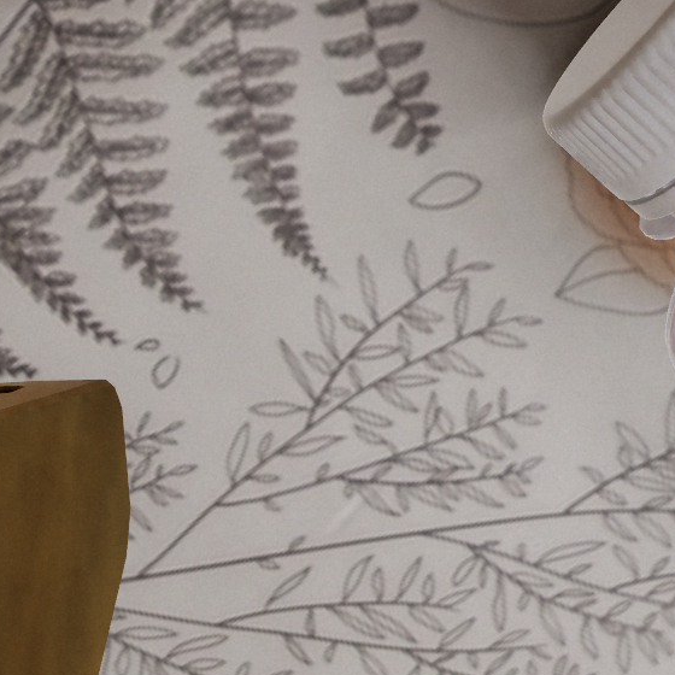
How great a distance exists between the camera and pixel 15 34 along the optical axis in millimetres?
185

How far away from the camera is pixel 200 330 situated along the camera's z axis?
0.197 meters

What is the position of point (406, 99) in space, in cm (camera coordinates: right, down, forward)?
(0.9, -3.1, 18.3)

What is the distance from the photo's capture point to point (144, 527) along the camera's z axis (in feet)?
0.681

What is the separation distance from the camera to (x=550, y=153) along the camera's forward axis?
0.184 m

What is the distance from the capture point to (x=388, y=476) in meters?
0.202

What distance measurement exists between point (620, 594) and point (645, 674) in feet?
0.046

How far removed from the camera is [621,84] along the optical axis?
139mm

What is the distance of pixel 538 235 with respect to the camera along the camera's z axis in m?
0.188

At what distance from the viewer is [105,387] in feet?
0.334

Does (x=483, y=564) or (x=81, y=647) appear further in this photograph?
(x=483, y=564)

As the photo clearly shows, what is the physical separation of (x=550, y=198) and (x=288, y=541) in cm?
6.3

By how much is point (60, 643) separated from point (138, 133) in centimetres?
10.6

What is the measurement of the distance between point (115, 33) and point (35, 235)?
0.098 feet

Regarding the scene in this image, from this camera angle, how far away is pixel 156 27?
18.3cm

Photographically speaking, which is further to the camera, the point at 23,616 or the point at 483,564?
the point at 483,564

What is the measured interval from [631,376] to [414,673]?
0.184ft

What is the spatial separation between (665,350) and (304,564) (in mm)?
61

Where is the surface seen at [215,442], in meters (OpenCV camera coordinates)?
(-0.017, 0.015, 0.202)

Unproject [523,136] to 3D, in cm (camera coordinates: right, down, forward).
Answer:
(2.4, -2.6, 18.4)
